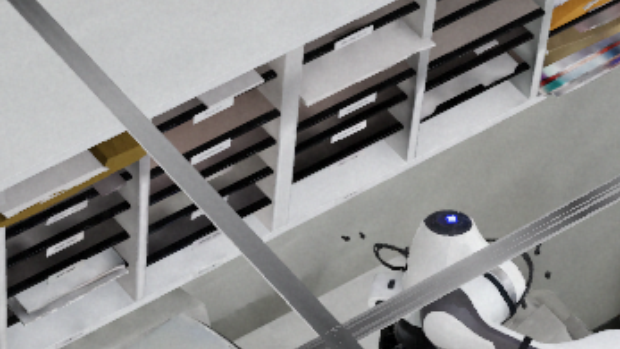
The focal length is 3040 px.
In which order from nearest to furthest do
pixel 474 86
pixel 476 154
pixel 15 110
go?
1. pixel 15 110
2. pixel 474 86
3. pixel 476 154

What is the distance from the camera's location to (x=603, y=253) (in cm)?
598.7

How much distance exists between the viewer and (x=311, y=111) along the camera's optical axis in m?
4.459

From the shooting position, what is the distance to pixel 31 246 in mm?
4248

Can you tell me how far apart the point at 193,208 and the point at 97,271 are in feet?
0.555

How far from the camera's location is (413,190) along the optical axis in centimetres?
538.1

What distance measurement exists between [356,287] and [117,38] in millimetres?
924

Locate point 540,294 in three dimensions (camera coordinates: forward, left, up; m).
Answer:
(5.138, -0.389, -0.202)

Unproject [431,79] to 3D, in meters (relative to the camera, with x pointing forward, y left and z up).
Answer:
(4.610, -0.184, 0.143)

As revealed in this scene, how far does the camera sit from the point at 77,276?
4348mm

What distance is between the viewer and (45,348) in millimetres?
4380

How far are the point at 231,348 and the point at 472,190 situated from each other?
0.990 metres

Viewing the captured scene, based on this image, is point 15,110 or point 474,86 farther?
point 474,86

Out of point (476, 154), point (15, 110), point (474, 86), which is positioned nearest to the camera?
point (15, 110)

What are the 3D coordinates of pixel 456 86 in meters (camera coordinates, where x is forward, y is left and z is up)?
(4.696, -0.226, 0.135)

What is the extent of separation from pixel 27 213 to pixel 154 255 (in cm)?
35.0

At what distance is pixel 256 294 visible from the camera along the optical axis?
5.275 meters

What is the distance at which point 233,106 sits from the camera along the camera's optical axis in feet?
14.343

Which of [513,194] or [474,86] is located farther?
[513,194]

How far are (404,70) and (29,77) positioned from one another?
62.8 centimetres

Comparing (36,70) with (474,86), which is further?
(474,86)

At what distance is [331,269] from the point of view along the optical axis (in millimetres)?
5378

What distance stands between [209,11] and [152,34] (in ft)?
0.310
